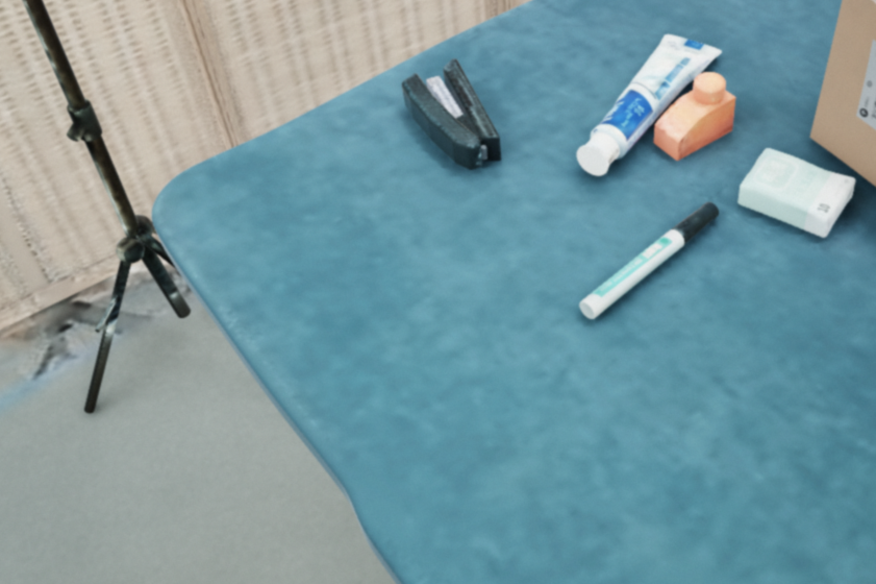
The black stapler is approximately 5.6cm in width.
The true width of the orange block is 7.0cm.
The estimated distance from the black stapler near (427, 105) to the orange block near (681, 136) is 21.9cm.
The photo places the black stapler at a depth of 92.7cm.
